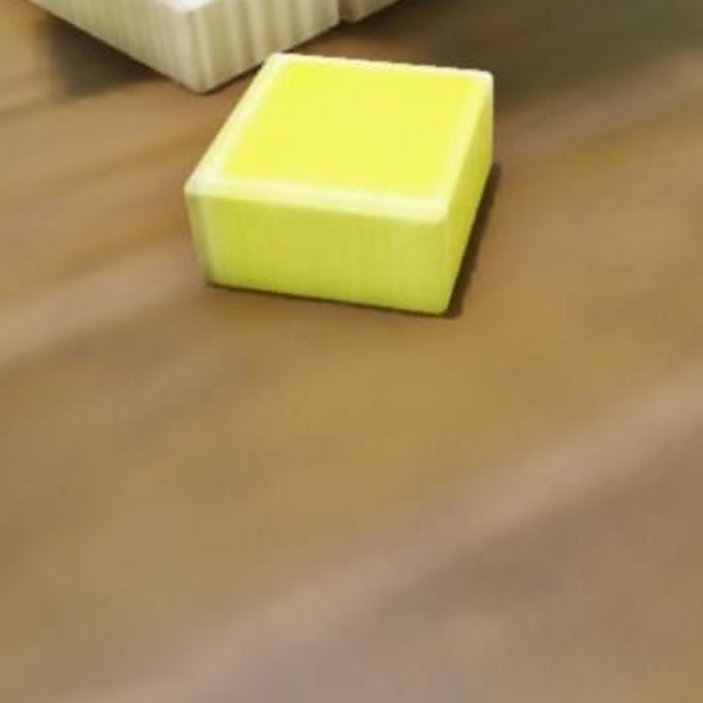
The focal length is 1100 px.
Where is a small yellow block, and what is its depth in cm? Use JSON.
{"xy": [307, 183], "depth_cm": 12.0}
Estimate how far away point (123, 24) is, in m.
0.168
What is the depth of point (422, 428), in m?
0.112
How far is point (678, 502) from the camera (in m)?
0.103
